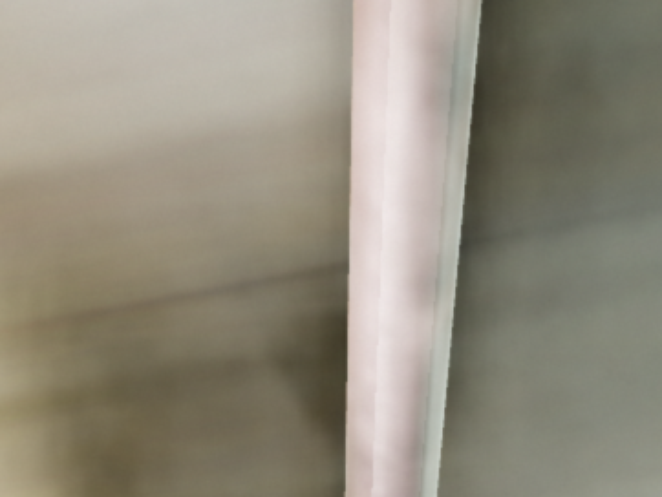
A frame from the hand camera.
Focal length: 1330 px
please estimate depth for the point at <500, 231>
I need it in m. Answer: That's 0.113 meters.
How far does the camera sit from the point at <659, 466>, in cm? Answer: 13.6 centimeters from the camera.
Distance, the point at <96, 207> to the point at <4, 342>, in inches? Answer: roughly 0.8 inches
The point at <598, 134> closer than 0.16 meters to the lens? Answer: Yes
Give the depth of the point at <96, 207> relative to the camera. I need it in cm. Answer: Close to 11.1 centimeters.
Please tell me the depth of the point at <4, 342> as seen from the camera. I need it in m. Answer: Roughly 0.123 meters from the viewpoint.
